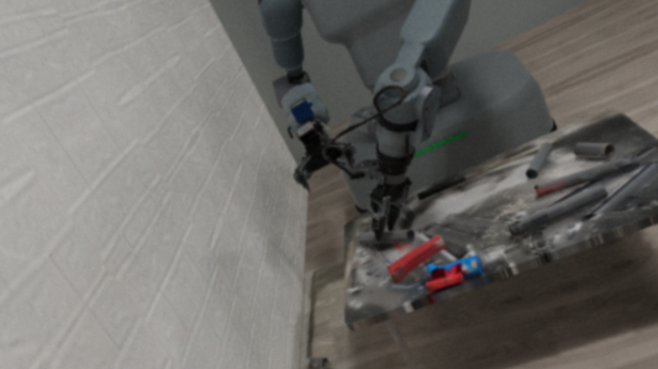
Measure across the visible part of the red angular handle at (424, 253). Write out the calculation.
Physical size ≈ 11.7 cm
Endpoints: (390, 276), (443, 241)
Size in the image = √((443 − 390)² + (276 − 241)²) = 64 px
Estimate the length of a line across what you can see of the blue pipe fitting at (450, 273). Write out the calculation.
Physical size ≈ 8.2 cm
Endpoints: (429, 277), (482, 268)
Size in the image = √((482 − 429)² + (277 − 268)²) = 54 px
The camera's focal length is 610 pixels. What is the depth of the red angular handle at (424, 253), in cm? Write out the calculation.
Distance = focal length × physical size / size in the image = 610 × 11.7 / 64 = 111.5 cm
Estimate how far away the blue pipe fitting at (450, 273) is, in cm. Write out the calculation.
Distance = focal length × physical size / size in the image = 610 × 8.2 / 54 = 92.6 cm
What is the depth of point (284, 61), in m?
1.692
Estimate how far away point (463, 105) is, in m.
1.619
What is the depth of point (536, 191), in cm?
107.1
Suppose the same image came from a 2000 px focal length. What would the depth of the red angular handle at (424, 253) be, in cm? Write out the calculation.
Distance = focal length × physical size / size in the image = 2000 × 11.7 / 64 = 365.6 cm
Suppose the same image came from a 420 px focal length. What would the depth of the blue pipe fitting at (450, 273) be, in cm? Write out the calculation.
Distance = focal length × physical size / size in the image = 420 × 8.2 / 54 = 63.8 cm
